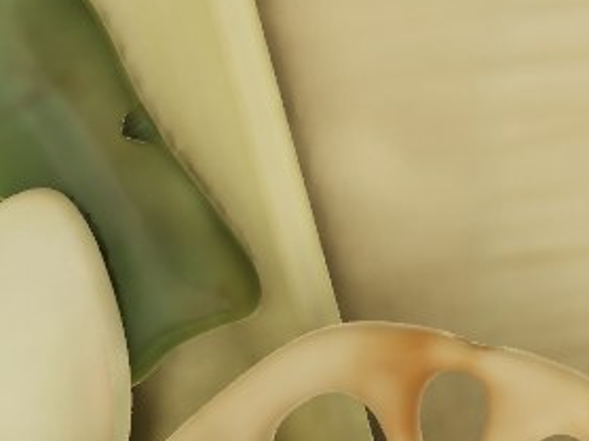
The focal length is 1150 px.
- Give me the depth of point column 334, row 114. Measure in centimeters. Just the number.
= 16.2
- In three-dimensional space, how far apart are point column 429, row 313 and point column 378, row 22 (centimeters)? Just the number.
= 4.2
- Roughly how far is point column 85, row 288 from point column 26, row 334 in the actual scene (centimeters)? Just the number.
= 0.9
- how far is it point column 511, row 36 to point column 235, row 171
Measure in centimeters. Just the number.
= 4.3
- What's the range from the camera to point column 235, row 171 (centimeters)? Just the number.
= 15.5
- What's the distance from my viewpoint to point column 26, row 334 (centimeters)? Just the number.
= 14.4
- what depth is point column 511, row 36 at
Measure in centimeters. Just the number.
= 16.0
